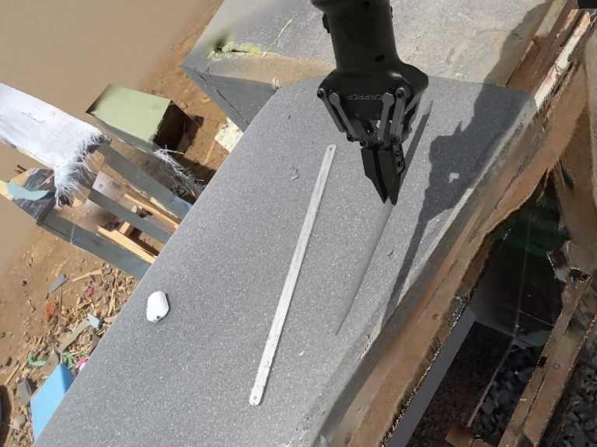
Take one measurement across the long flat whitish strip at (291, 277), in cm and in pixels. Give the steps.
Actual size ≈ 30.3 cm
Endpoints: (253, 405), (331, 144)
Size in pixels = √((331 - 253)² + (405 - 144)²) = 272 px
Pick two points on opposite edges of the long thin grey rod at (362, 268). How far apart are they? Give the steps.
Actual size ≈ 13.2 cm
Endpoints: (335, 335), (390, 201)
Size in pixels = √((390 - 335)² + (335 - 201)²) = 145 px
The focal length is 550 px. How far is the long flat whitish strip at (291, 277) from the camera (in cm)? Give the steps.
Distance from the camera = focal length × actual size / size in pixels = 550 × 30.3 / 272 = 61.3 cm
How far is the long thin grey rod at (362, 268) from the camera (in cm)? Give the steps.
Distance from the camera = focal length × actual size / size in pixels = 550 × 13.2 / 145 = 50.1 cm
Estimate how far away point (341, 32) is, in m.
0.415
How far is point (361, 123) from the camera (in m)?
0.489
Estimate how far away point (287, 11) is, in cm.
84.7
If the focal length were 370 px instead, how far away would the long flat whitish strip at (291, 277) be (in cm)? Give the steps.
Distance from the camera = focal length × actual size / size in pixels = 370 × 30.3 / 272 = 41.2 cm
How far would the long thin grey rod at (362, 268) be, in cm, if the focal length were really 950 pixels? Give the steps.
Distance from the camera = focal length × actual size / size in pixels = 950 × 13.2 / 145 = 86.5 cm
